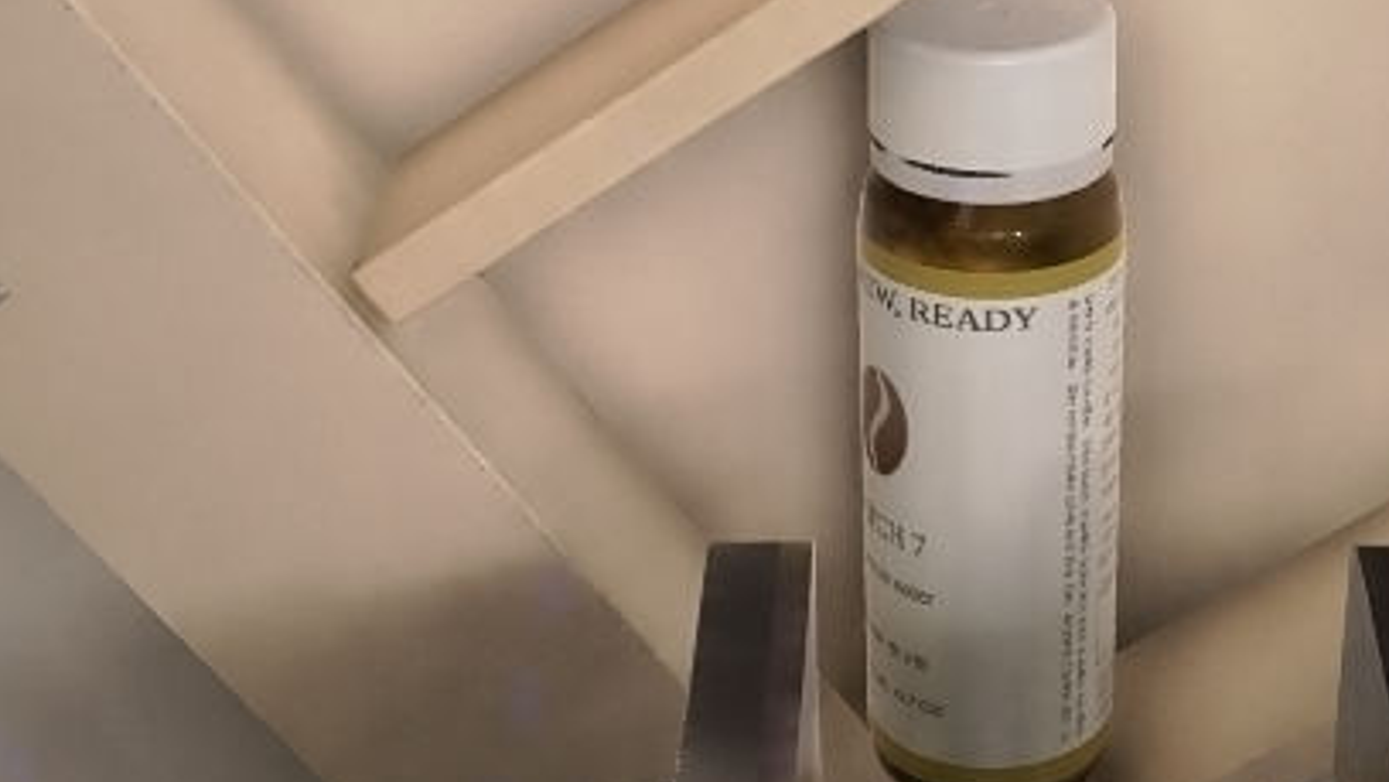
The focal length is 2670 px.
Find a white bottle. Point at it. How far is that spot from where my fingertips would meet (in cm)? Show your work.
Where the fingertips would meet: at (1083, 654), depth ≈ 18.9 cm
White bottle: at (994, 571), depth ≈ 24.2 cm
Forward = object depth − fingertip depth = 24.2 − 18.9 = 5.3 cm
Right of the fingertips ≈ -0.5 cm
Down from the fingertips ≈ 0.0 cm
Total distance = √(forward² + right² + down²) = √(5.3² + (-0.5)² + 0.0²) = 5.3 cm
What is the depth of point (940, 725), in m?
0.251
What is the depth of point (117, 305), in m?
0.229
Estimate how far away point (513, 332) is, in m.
0.257
